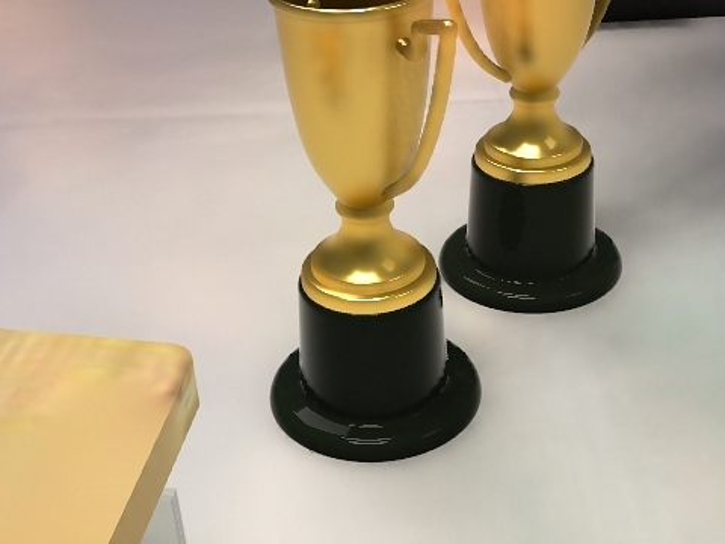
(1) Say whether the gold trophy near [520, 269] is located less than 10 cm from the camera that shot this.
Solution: No
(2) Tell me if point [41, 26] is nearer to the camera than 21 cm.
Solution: No
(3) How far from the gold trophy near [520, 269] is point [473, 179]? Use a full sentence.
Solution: The distance from point [473, 179] to the gold trophy near [520, 269] is 2.6 cm.
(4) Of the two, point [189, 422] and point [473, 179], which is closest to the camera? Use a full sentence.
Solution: Between point [473, 179] and point [189, 422], the nearer to the camera turns out to be point [189, 422].
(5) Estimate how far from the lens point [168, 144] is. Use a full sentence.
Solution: Point [168, 144] lies at roughly 37.8 cm from the camera.
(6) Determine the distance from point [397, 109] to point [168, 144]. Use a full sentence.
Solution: Measured in 3D, the distance from point [397, 109] to point [168, 144] is 18.2 cm.
